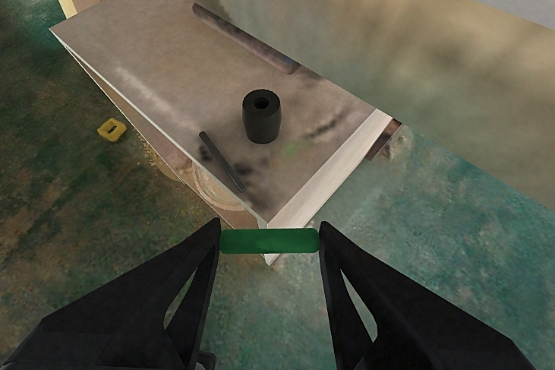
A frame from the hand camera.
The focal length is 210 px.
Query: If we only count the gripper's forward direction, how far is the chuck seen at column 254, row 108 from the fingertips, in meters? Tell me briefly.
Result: 0.173 m from the fingertips.
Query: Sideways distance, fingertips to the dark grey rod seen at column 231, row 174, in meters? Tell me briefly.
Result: 0.047 m to the left, more or less.
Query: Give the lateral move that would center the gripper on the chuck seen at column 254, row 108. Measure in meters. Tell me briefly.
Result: Looks like 0.020 m to the left.
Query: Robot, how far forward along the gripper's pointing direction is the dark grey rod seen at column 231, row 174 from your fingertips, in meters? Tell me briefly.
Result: About 0.138 m.
